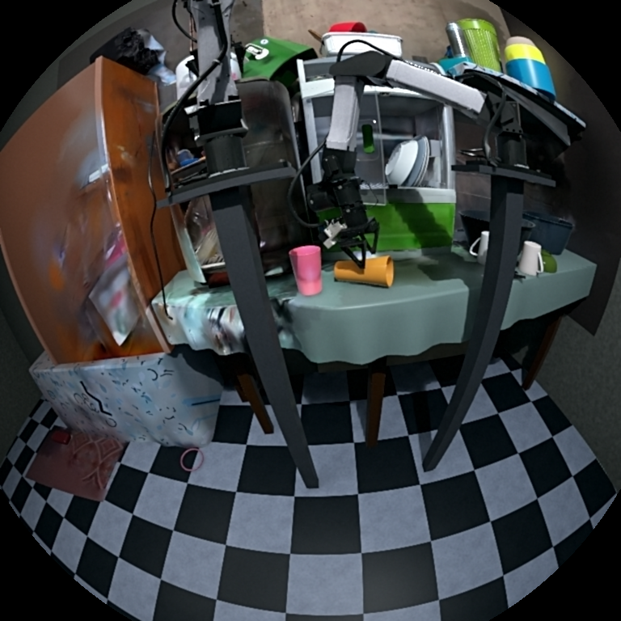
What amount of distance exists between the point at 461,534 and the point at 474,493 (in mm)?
201

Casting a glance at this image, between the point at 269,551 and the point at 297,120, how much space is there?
179.1 cm

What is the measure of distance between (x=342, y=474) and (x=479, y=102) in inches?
51.64

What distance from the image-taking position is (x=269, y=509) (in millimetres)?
808

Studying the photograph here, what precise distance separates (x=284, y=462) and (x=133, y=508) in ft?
2.889

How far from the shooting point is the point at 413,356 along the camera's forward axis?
1.461 meters

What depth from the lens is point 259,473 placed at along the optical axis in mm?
975

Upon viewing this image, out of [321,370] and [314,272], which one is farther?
[321,370]

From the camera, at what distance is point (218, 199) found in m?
0.340

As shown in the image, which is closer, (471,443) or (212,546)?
(212,546)

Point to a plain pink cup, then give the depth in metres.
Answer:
(310, 270), 0.577 metres

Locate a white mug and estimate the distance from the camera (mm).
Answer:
(532, 257), 537 mm

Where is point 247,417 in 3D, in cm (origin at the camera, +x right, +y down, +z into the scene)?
(-36.2, 61.2, 128.7)

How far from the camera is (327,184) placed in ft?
1.763

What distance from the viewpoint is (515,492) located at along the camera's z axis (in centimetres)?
60.4

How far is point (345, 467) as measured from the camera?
96.1cm

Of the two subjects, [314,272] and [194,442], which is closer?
[314,272]

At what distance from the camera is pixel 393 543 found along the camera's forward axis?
606mm

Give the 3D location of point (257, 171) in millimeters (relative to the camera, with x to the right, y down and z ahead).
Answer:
(-75, -198, 307)

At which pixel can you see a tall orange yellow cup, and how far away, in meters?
[372, 273], 0.581 meters
